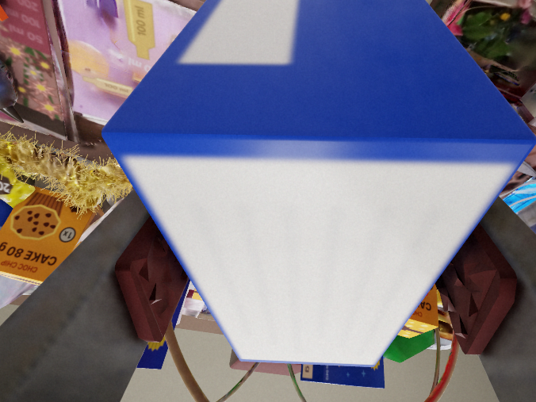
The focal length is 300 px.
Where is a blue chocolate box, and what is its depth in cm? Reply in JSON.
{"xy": [323, 98], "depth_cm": 3.3}
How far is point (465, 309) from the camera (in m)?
0.042
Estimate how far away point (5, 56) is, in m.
0.318
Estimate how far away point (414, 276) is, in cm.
4.9
